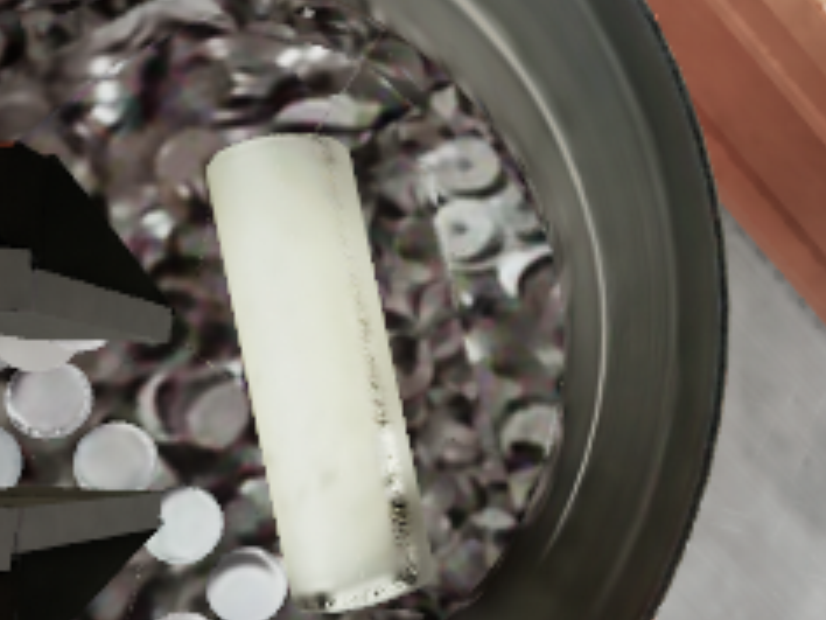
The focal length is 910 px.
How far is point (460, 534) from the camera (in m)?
0.24
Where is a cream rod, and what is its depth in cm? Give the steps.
Position in the image: (337, 439)
Endpoints: (271, 136), (367, 605)
Apparent size = √((367 - 271)² + (605 - 136)²) = 479 px
True size ≈ 10.6 cm
Distance from the camera = focal length · true size / apparent size = 910 · 10.6 / 479 = 20.1 cm
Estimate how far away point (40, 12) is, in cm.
23.3
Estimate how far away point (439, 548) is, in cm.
24.1
